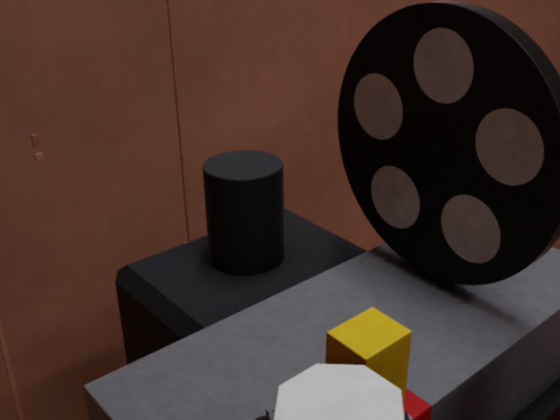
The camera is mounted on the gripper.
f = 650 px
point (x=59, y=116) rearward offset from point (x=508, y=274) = 0.182 metres.
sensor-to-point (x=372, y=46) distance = 0.242 metres.
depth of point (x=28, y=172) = 0.403 metres.
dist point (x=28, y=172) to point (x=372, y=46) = 0.247 metres.
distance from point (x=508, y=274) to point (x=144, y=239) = 0.309 metres.
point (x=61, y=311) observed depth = 0.450 metres.
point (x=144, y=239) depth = 0.477 metres.
